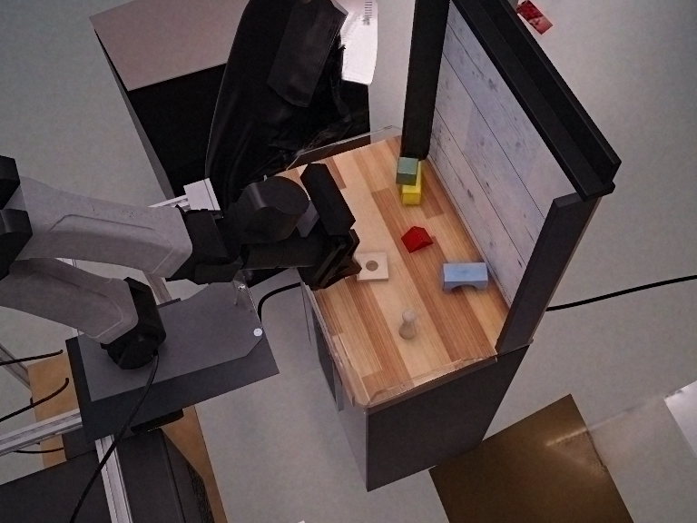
From the viewpoint of this shot, is the surface at (388, 441) under 600 millimeters away? Answer: no
Depth order question: does the red triangular roof block at pixel (415, 233) come after the surface at (187, 139) going away from the camera? Answer: no
Report the depth value at the yellow block at pixel (411, 192). Give it in millimeters. Answer: It's roughly 1072 millimeters from the lens.
How far is the bridge block at pixel (459, 275) from where the picture was taken? Give it in millimeters. Answer: The depth is 1003 millimeters.
how far away is the surface at (366, 192) from the camera in this shot
Give it in millimeters. Answer: Depth: 1109 millimeters.
Camera-to-surface at (369, 465) range? Give it in millimeters. Answer: The surface at (369, 465) sits about 1236 millimeters away.
